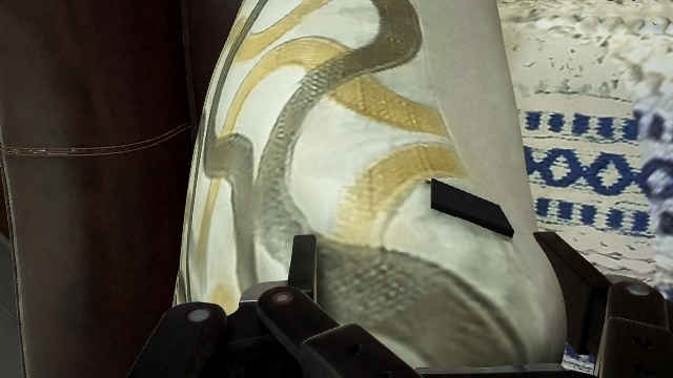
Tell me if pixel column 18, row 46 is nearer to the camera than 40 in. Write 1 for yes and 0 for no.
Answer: 1
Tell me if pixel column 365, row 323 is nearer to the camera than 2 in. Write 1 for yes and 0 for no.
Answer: 0
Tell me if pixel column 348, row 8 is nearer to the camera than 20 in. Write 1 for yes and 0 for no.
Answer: 1
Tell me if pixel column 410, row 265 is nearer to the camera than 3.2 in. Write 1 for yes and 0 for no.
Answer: 0
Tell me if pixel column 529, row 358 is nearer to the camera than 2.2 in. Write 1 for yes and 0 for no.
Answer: 0
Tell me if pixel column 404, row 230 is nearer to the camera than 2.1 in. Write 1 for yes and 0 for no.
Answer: 0
